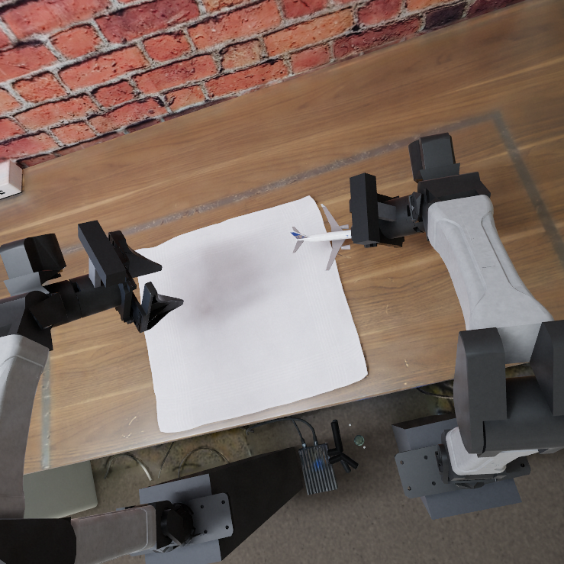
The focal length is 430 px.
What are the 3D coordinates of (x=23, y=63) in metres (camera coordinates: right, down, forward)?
(-0.513, -0.433, 0.854)

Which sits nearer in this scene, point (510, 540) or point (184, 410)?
point (184, 410)

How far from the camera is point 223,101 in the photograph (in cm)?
104.4

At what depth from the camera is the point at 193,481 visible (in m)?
0.791

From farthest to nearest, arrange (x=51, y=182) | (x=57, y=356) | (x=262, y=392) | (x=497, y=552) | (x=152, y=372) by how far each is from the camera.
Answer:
(x=497, y=552) > (x=51, y=182) > (x=57, y=356) > (x=152, y=372) > (x=262, y=392)

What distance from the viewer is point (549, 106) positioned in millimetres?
861

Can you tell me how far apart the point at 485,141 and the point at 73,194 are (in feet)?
3.064

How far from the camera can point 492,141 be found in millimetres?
864

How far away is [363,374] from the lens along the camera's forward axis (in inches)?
30.50

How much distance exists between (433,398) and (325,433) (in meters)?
0.408

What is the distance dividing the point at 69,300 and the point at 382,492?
1.318 metres

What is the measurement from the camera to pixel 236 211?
36.97 inches

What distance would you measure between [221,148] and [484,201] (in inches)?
26.66

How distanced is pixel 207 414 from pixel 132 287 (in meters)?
0.338

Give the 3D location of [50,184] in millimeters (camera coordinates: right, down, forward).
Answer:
(-576, -243, 1074)

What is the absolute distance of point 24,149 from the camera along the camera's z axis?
1.074 meters

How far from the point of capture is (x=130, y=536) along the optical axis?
59.1 centimetres

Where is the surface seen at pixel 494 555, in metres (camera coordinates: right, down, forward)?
(0.671, 0.864, 1.377)

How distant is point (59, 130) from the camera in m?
1.032

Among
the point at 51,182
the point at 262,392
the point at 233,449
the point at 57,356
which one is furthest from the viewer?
the point at 233,449

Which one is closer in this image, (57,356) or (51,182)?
(57,356)

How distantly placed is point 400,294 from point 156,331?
49.3cm

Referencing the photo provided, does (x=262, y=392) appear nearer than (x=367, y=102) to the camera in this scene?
Yes
